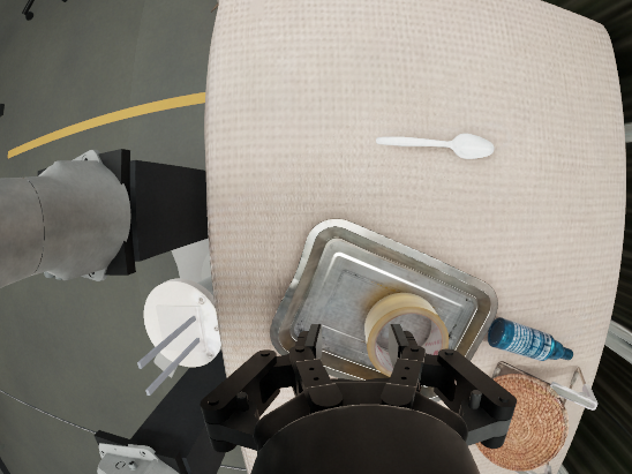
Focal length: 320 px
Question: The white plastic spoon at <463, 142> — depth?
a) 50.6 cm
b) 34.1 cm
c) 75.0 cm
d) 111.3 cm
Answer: b)

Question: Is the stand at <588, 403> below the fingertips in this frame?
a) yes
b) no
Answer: a)

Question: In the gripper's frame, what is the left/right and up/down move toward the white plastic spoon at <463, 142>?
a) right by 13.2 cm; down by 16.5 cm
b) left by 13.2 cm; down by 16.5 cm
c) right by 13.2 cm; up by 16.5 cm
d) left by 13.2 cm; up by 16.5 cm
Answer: c)

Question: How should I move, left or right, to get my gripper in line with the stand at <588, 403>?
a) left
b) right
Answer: b)

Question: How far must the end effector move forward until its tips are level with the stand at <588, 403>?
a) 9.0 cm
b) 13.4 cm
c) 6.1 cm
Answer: c)

